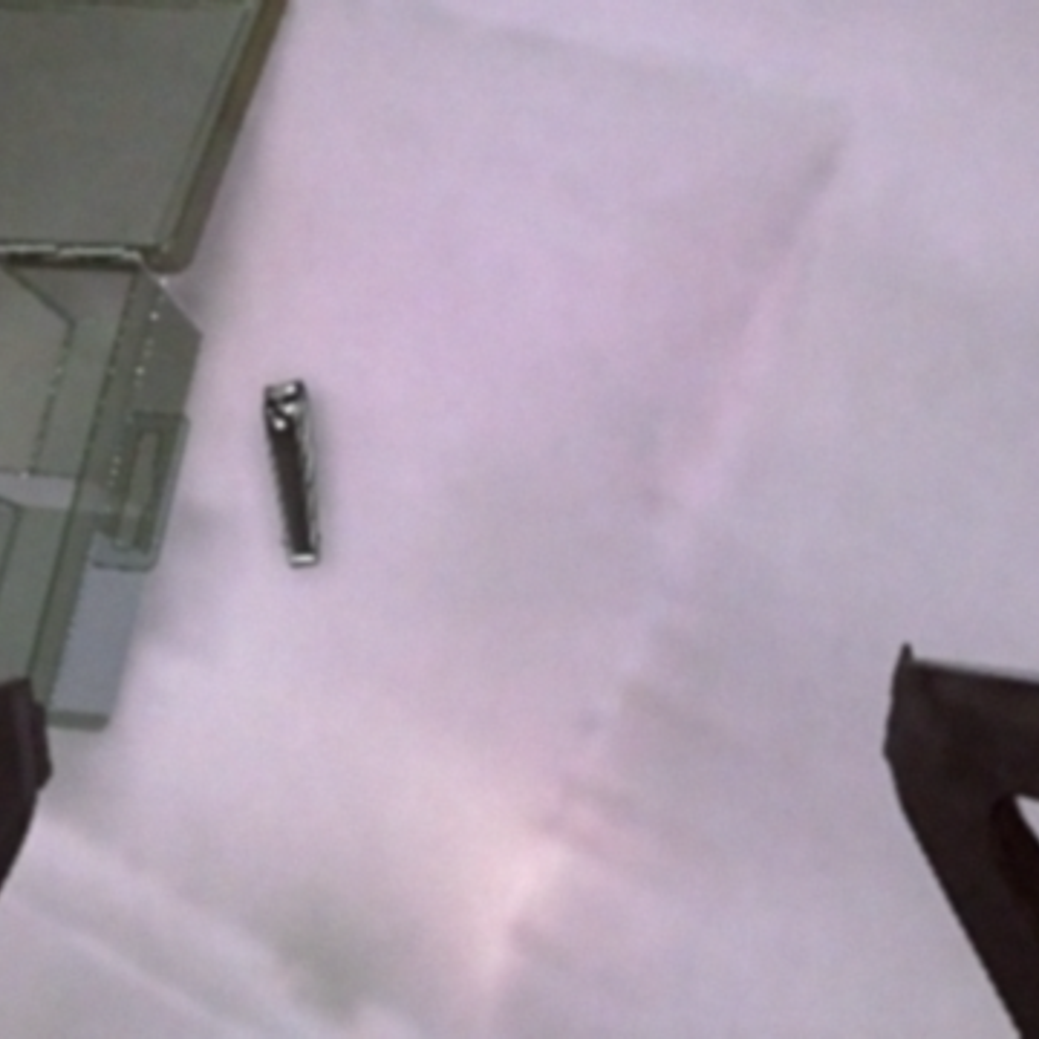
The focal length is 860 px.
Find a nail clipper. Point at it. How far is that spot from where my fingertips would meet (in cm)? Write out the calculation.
Where the fingertips would meet: at (469, 721), depth: about 9.6 cm
Nail clipper: at (287, 434), depth: about 24.4 cm
Ahead = object depth - fingertip depth = 24.4 - 9.6 = 14.8 cm
Right of the fingertips: about -5.4 cm
Down from the fingertips: about -4.6 cm
Total distance = sqrt(ahead^2 + right^2 + down^2) = sqrt(14.8^2 + (-5.4)^2 + (-4.6)^2) = 16.4 cm
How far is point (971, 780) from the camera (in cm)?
8.0
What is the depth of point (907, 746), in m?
0.091
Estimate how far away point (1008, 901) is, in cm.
7.5
